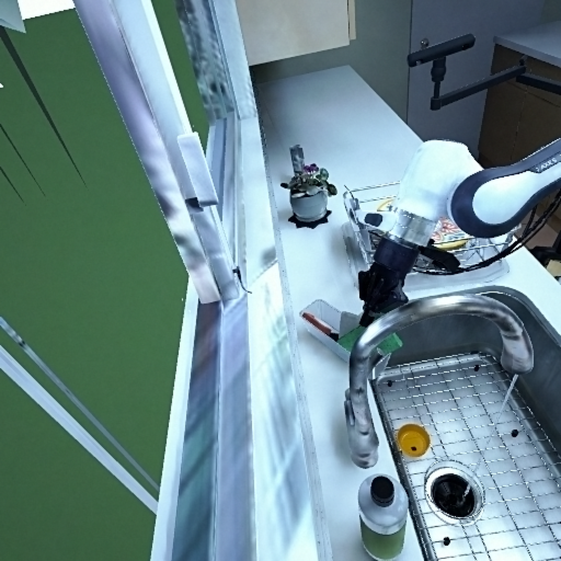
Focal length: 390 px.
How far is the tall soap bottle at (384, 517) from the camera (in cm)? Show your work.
Physical size ≈ 6.3 cm
Edge pixels: (359, 517), (406, 517)
Size in the image = 406 - 359 = 47 px
Distance from the camera = focal length * physical size / size in the image = 390 * 6.3 / 47 = 52.3 cm
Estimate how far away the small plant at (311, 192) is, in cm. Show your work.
Physical size ≈ 16.5 cm
Edge pixels: (300, 171), (323, 216)
Size in the image = sqrt((323 - 300)^2 + (216 - 171)^2) = 51 px
Distance from the camera = focal length * physical size / size in the image = 390 * 16.5 / 51 = 126.2 cm
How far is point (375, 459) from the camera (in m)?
0.694
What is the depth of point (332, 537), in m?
0.628
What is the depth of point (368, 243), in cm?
105.3
